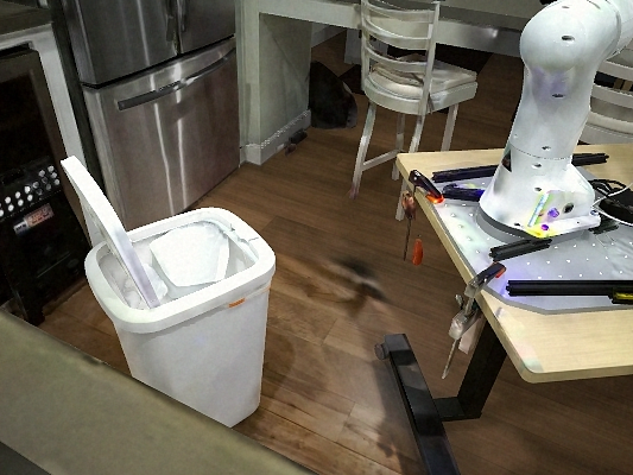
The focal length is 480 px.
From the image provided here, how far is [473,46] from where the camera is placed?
6.143ft

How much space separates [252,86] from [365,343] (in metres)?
1.420

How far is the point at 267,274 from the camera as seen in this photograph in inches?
43.22

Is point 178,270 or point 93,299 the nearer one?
point 178,270

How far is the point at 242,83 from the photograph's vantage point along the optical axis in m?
2.419

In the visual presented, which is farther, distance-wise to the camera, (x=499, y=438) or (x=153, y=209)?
(x=153, y=209)

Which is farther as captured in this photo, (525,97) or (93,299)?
(93,299)

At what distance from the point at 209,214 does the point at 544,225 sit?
2.566 feet

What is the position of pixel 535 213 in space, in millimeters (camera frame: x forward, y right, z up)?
(882, 394, 44)

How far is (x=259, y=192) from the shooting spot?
95.63 inches

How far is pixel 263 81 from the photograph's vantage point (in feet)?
7.897

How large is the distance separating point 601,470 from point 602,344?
0.859 meters

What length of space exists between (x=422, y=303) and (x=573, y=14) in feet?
4.346

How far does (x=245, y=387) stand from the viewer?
1.320m

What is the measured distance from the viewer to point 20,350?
0.448m

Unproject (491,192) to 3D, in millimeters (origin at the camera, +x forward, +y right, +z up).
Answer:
(939, 336, 86)

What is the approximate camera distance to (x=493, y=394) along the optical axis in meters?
1.555

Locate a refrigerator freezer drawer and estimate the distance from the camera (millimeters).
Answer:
(154, 145), 1896 millimeters
